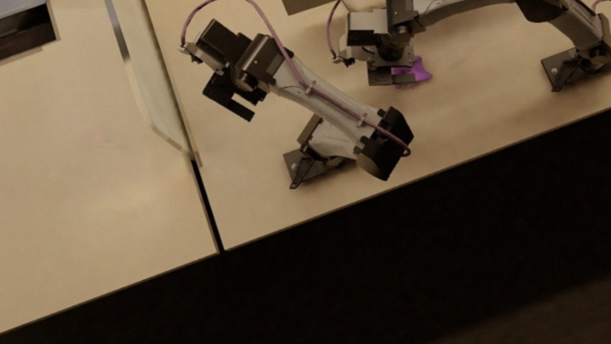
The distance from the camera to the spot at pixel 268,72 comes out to one hundred one centimetres.
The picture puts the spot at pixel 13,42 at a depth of one hundred seventy-one centimetres.
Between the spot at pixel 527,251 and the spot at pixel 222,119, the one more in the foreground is the spot at pixel 222,119.
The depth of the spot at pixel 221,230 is one hundred forty-three centimetres.
